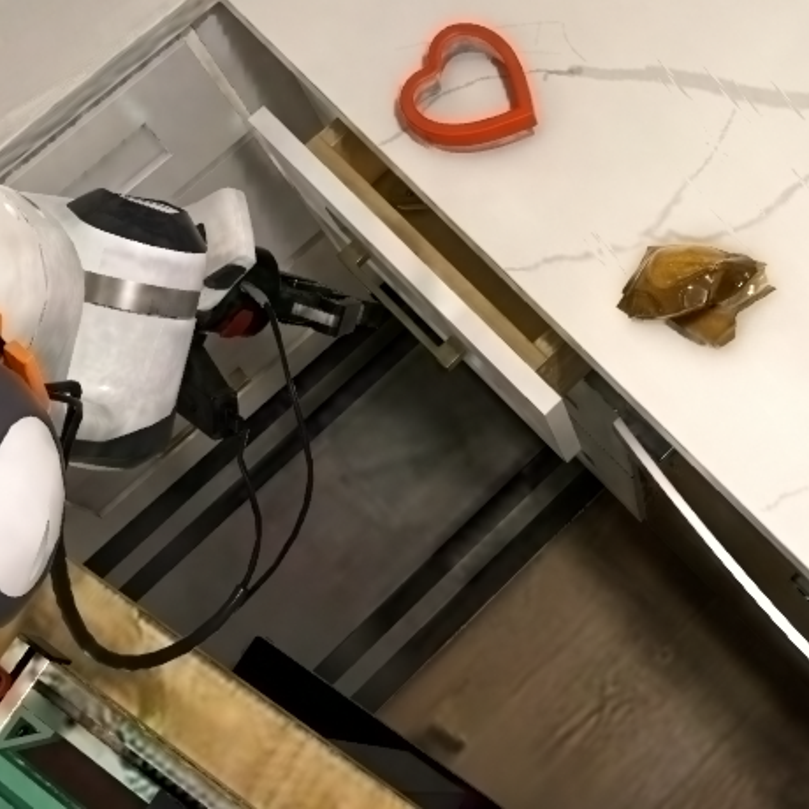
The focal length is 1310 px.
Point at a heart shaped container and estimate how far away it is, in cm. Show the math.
Pixel: (512, 122)
Opposite edges: (447, 26), (478, 150)
Size in the image = sqrt((478 - 447)**2 + (150 - 26)**2) = 128 px
True size ~ 10.0 cm
Depth = focal length * true size / size in the image = 1310 * 10.0 / 128 = 102.3 cm
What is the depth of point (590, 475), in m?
1.835
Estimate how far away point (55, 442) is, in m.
0.532
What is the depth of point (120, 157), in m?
1.218
